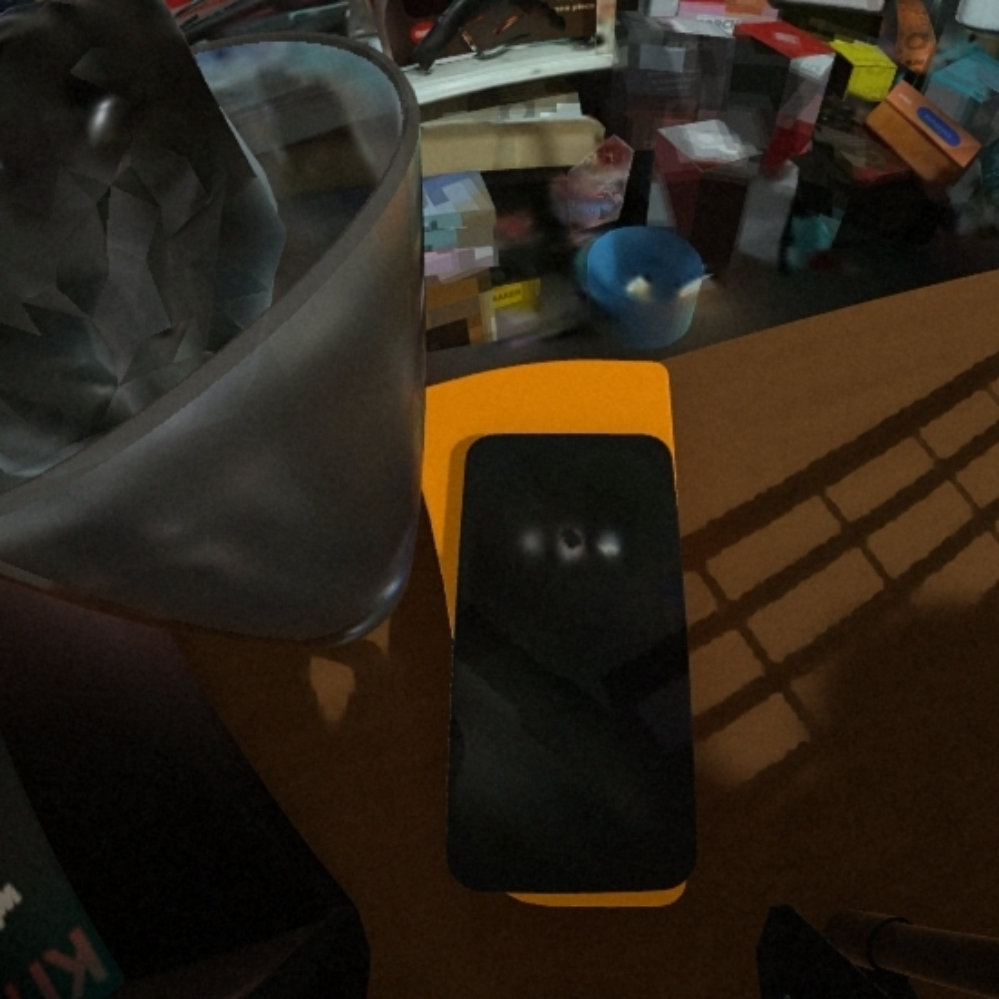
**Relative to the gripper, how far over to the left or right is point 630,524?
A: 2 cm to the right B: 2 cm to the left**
A

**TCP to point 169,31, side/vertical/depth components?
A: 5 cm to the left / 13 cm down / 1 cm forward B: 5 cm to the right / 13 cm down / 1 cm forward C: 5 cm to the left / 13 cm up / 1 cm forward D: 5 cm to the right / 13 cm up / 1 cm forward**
C

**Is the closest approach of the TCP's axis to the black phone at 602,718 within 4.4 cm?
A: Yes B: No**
A

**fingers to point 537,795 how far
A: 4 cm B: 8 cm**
B

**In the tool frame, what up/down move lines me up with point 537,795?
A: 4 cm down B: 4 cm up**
A

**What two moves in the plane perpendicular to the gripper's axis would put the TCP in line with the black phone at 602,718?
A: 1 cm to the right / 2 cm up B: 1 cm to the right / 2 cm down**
B

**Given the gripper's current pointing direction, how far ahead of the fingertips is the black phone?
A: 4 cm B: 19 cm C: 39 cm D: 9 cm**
D

